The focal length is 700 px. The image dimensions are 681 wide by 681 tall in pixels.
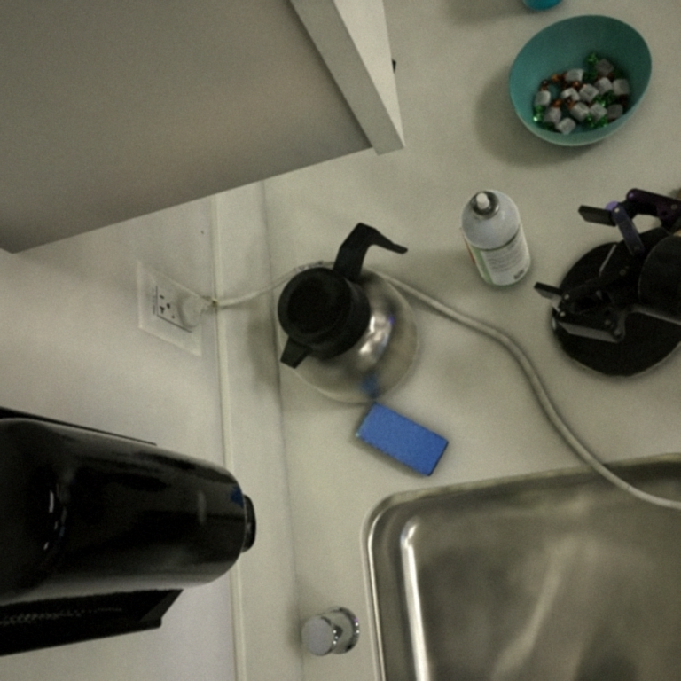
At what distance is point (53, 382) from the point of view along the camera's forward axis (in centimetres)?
56.9

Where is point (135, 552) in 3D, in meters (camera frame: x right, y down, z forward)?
(-0.128, 0.132, 0.437)

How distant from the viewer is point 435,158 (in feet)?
3.242

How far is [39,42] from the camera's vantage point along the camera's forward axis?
0.350 meters

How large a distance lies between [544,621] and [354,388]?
15.92 inches

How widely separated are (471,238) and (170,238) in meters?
0.338

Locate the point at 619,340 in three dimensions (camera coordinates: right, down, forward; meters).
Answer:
(0.258, 0.000, 0.650)

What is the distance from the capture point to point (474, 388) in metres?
0.883

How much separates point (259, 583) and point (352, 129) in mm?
553

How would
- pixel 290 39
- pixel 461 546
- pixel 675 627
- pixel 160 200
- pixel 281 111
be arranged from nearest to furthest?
pixel 290 39, pixel 281 111, pixel 160 200, pixel 675 627, pixel 461 546

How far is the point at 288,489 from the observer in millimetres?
931

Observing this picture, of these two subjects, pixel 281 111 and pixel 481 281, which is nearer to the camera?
pixel 281 111

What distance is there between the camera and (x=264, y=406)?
914 millimetres

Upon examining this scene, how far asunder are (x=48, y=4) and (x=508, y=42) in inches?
31.96

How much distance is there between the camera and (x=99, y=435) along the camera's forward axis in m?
0.448

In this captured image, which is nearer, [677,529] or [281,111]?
[281,111]

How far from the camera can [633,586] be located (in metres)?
0.896
